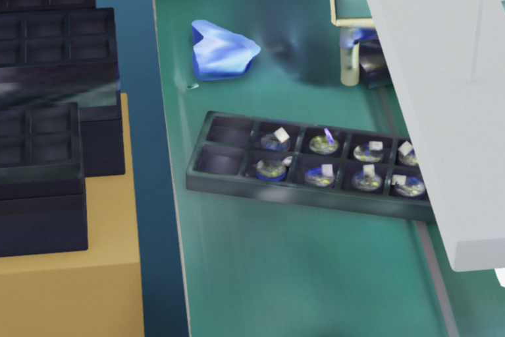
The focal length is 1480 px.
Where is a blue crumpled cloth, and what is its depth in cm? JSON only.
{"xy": [232, 49], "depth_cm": 218.2}
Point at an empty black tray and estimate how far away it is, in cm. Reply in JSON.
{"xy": [22, 152], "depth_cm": 213.7}
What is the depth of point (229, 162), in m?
2.042
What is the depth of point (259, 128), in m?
2.094
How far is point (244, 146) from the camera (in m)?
2.042
